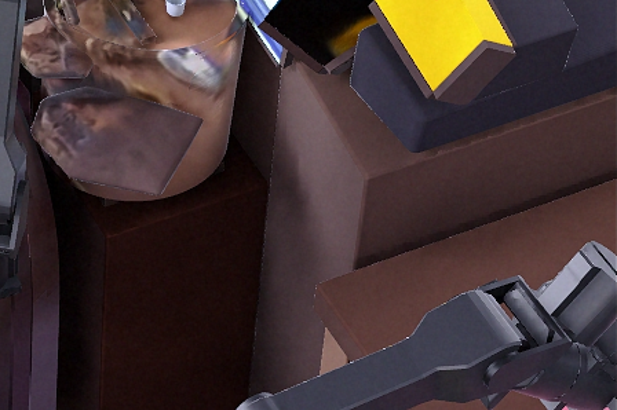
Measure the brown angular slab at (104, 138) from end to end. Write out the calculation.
Physical span ~ 16.6 cm
Opposite edges: (33, 121), (183, 157)
Span in the image = sqrt((183 - 33)**2 + (157 - 121)**2) = 154 px
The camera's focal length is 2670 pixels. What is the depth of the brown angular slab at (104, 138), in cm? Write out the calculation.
Depth = focal length * physical span / span in the image = 2670 * 16.6 / 154 = 287.8 cm
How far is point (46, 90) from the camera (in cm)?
297.3
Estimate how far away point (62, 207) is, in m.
3.10
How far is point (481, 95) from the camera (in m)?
2.77
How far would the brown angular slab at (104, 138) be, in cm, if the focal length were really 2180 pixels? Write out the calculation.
Depth = focal length * physical span / span in the image = 2180 * 16.6 / 154 = 235.0 cm
